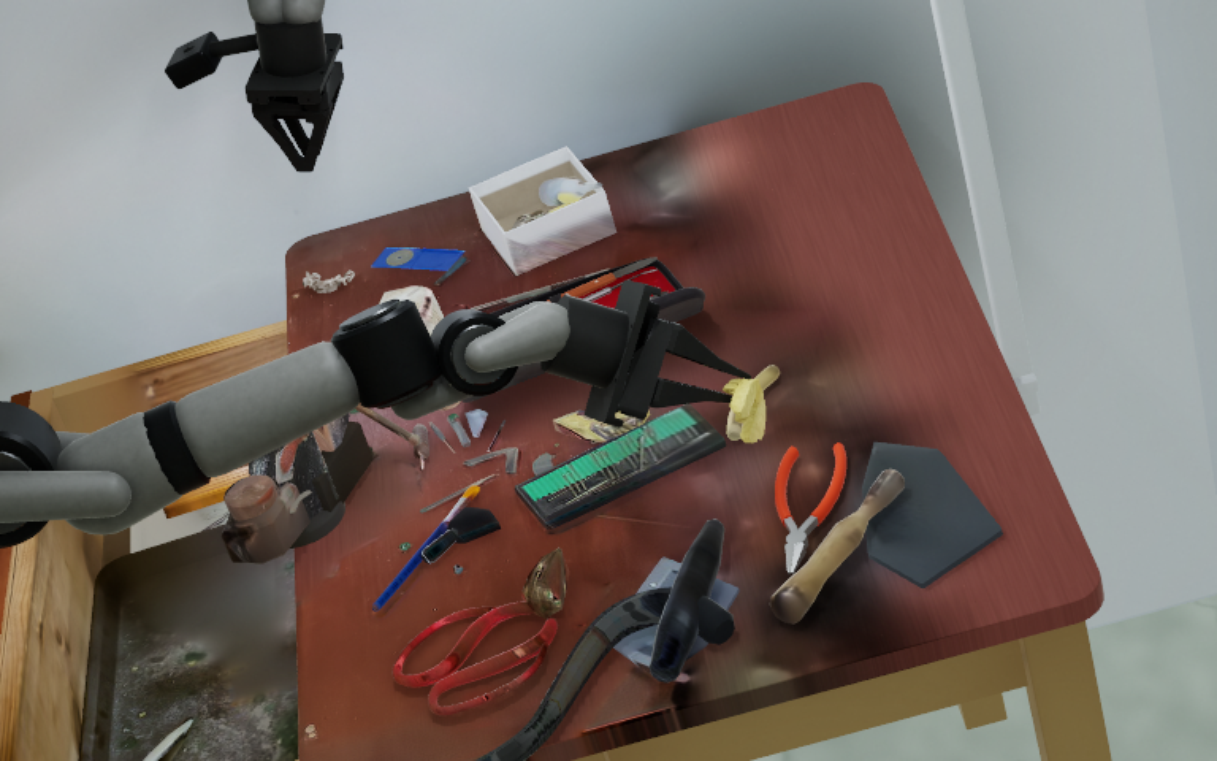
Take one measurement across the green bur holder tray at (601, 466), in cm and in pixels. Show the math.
Physical span ≈ 15.5 cm
Edges: (529, 509), (709, 423)
Apparent span = sqrt((709 - 529)^2 + (509 - 423)^2) = 199 px
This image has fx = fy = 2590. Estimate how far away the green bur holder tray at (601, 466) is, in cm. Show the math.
Depth = focal length * physical span / apparent span = 2590 * 15.5 / 199 = 201.7 cm
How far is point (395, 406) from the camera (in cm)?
180.1
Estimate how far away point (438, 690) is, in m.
1.813
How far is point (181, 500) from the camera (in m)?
2.077
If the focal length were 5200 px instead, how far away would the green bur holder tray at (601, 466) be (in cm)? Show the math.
Depth = focal length * physical span / apparent span = 5200 * 15.5 / 199 = 405.0 cm
